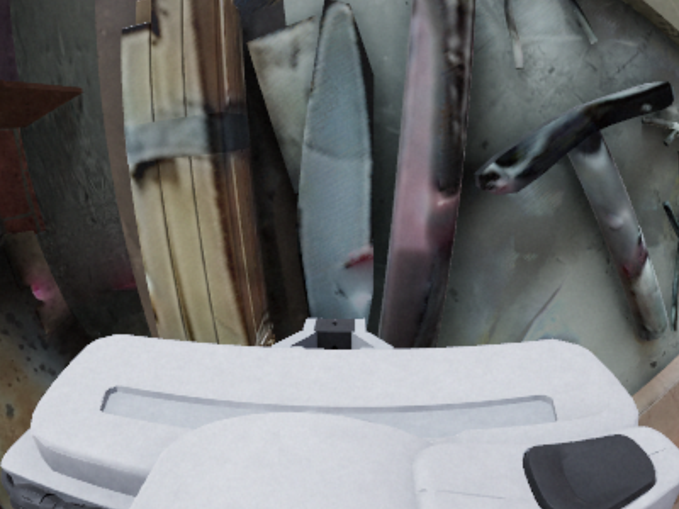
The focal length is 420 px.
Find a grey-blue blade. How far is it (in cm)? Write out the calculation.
Pixel: (336, 87)
Endpoints: (300, 162), (373, 162)
Apparent size = 373 − 300 = 73 px
True size ≈ 3.5 cm
Distance from the camera = focal length × true size / apparent size = 420 × 3.5 / 73 = 20.1 cm
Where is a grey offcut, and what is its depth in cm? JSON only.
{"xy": [291, 85], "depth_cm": 19.6}
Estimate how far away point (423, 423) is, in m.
0.111
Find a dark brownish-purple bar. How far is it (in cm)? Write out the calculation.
Pixel: (409, 328)
Endpoints: (397, 158), (463, 165)
Apparent size = √((463 − 397)² + (165 − 158)²) = 66 px
True size ≈ 3.1 cm
Distance from the camera = focal length × true size / apparent size = 420 × 3.1 / 66 = 19.7 cm
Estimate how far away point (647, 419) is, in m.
0.218
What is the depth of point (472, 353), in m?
0.144
